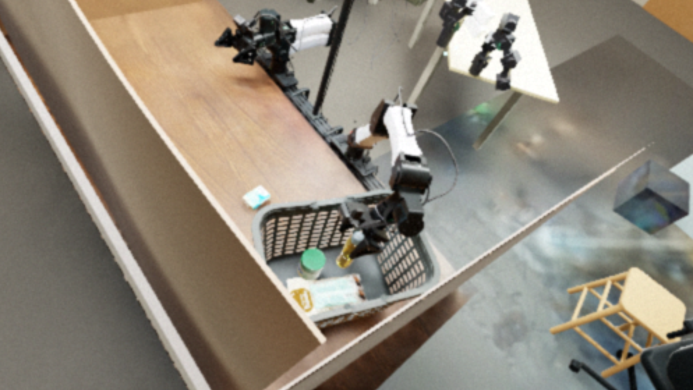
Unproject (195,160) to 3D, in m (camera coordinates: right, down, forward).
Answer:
(-0.500, -0.113, 1.303)

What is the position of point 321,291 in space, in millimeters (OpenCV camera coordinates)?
(-68, 266, 1071)

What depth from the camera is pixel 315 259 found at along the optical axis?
1.091 m

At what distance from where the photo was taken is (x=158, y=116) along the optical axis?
1.365 metres

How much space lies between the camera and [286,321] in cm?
32.7

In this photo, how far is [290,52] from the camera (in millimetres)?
1521

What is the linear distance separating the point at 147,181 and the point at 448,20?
76.10 inches

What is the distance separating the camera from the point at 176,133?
4.414 feet

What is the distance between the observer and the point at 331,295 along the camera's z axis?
1.072 meters

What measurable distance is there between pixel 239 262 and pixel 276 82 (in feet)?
4.509

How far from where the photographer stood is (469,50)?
86.11 inches

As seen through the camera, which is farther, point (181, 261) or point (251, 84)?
point (251, 84)

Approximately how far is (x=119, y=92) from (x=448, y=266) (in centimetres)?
114.3

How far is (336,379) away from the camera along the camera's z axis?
103.7cm

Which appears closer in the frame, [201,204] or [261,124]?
[201,204]

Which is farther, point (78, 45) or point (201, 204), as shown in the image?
point (78, 45)

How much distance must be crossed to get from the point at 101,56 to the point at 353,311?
0.670 metres
